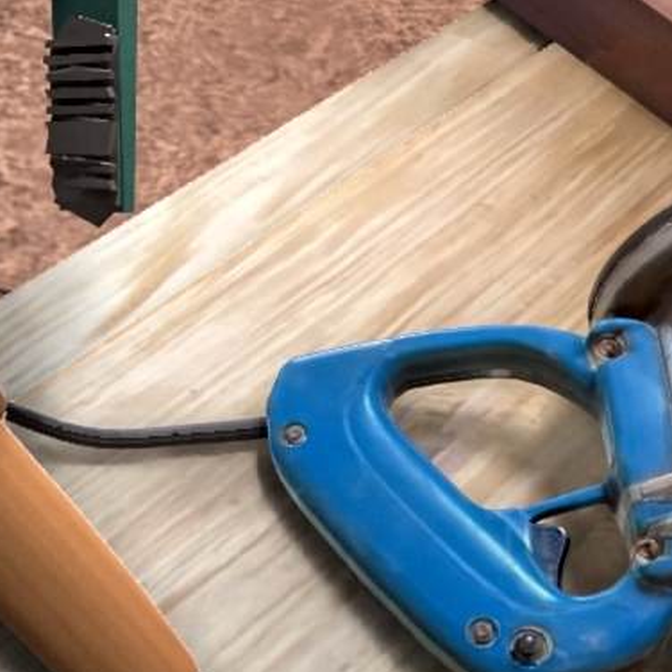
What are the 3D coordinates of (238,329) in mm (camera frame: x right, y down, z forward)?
(-35, -2, 505)

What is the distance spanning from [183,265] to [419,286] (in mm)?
89

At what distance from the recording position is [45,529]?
15.40 inches

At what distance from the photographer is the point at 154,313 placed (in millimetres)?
503

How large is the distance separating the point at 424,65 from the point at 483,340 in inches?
8.21

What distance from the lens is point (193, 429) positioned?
0.46m

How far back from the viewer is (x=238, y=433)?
0.47 metres

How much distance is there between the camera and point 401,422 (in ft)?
1.61

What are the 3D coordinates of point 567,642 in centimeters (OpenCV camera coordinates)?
(6.7, 8.8, 40.4)

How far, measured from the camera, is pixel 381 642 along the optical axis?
434 millimetres

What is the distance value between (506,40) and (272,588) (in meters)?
0.32

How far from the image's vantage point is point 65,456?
457mm

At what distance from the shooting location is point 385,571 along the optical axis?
0.42 m

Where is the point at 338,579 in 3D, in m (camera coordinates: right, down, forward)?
(0.001, 0.078, 0.446)

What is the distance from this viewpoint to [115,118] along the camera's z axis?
357 millimetres
